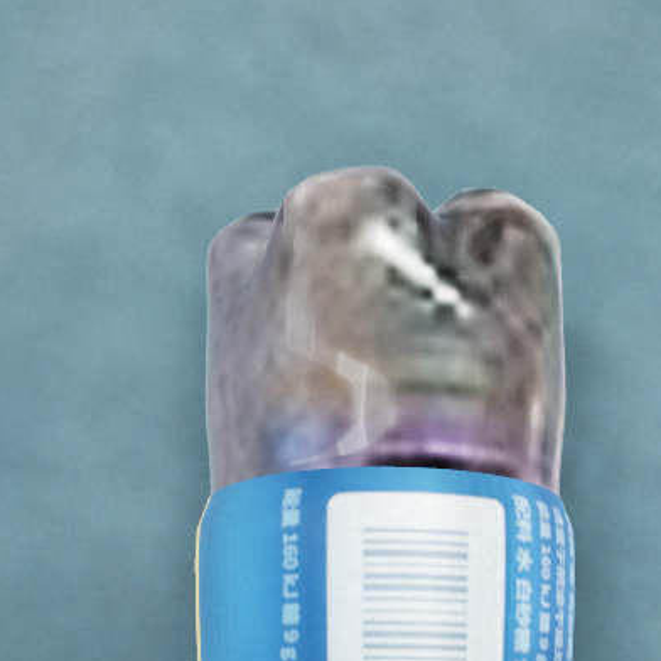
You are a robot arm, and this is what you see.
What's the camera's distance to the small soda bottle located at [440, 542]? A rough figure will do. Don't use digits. sixteen centimetres
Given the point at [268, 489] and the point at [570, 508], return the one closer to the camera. the point at [268, 489]
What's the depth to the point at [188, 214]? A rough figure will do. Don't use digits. twenty-four centimetres
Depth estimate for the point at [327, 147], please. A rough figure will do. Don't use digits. twenty-five centimetres
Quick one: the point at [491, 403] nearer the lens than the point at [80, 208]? yes
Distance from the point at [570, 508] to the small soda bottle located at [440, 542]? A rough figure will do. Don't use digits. seven centimetres
